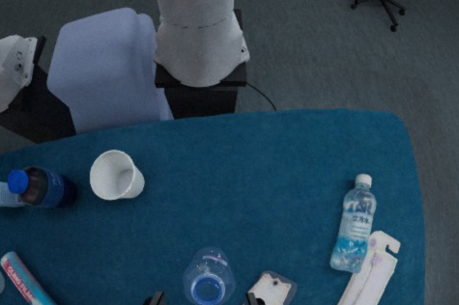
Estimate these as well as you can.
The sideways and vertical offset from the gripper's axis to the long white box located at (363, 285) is 26.6 cm to the right and 8.3 cm down.
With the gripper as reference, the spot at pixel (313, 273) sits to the right.
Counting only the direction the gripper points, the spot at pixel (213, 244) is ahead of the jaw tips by 21.6 cm.
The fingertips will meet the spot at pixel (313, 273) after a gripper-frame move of 18.0 cm to the right, 6.5 cm down and 20.6 cm forward.
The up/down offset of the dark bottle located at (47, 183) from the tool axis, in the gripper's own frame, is 9.3 cm up.
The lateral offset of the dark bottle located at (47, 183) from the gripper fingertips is 24.3 cm to the left.
